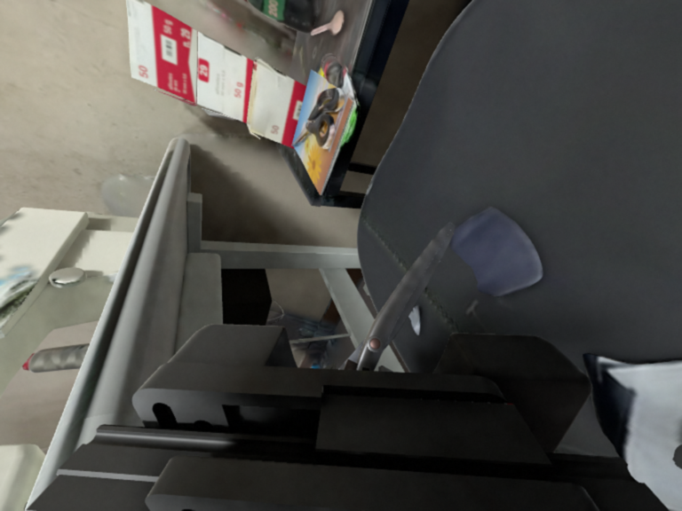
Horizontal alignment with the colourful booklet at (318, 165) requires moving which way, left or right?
left
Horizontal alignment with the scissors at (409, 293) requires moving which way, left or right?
right
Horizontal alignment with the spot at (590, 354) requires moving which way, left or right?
right
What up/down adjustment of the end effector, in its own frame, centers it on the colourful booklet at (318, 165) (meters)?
up by 0.116 meters
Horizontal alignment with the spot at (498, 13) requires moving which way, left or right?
right
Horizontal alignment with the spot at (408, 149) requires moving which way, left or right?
right
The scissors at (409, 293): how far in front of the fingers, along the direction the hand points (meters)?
around 0.036 meters
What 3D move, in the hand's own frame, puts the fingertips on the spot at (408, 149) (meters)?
right by 0.065 meters / up by 0.138 meters / forward by 0.231 meters
